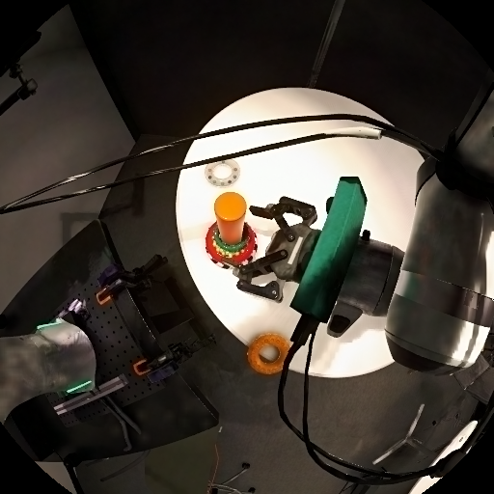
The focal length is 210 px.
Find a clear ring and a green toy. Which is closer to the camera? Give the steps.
Clear ring: pixel (233, 176), depth ≈ 44.6 cm
Green toy: pixel (243, 241), depth ≈ 34.8 cm
Depths: 34.8 < 44.6
Closer to the camera: green toy
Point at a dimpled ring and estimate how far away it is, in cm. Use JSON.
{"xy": [253, 361], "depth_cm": 36.4}
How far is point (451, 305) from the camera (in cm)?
7.8
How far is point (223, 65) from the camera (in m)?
0.926
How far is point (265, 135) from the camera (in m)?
0.507
